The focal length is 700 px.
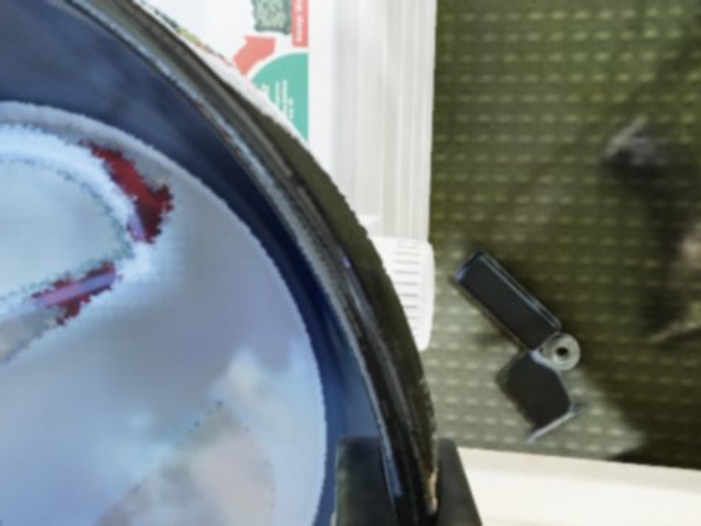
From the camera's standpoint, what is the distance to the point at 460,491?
9.1 cm

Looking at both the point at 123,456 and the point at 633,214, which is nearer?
the point at 123,456

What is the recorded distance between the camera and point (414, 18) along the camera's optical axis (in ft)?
1.92

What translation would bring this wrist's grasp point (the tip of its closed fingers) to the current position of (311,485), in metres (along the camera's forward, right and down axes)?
(0.031, -0.016, 0.009)

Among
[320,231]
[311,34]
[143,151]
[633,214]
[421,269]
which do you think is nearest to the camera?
[320,231]

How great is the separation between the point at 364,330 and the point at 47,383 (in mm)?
105

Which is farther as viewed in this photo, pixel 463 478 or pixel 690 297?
pixel 690 297

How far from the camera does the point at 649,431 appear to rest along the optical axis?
90.7cm

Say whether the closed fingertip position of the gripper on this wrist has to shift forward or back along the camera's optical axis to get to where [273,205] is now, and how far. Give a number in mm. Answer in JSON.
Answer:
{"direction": "back", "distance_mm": 34}

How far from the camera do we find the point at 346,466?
9.9 cm

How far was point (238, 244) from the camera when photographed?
14.1 cm

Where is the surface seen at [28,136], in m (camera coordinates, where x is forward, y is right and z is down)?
(0.147, -0.067, -0.026)

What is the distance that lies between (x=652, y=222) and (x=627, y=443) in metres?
0.29

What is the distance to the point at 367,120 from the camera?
16.68 inches

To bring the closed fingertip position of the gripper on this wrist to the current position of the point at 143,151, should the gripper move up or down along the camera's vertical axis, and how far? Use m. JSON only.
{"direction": "up", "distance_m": 0.059}

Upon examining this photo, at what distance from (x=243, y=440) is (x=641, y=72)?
0.83m

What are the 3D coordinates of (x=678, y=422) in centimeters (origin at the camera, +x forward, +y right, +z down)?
(89.8, 42.1, 20.5)

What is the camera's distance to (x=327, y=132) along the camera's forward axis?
0.34 metres

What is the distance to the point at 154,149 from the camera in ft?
0.46

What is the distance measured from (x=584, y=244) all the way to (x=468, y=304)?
167 millimetres

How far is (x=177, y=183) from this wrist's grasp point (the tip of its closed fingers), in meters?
0.07

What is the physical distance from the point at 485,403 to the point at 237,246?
855 mm

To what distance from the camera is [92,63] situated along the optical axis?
12.7 centimetres

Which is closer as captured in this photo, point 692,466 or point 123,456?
point 123,456

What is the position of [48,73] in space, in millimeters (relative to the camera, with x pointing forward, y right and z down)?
(135, -58, -36)

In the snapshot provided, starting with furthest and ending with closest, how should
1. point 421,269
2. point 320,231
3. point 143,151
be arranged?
point 421,269
point 143,151
point 320,231

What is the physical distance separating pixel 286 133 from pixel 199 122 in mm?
43
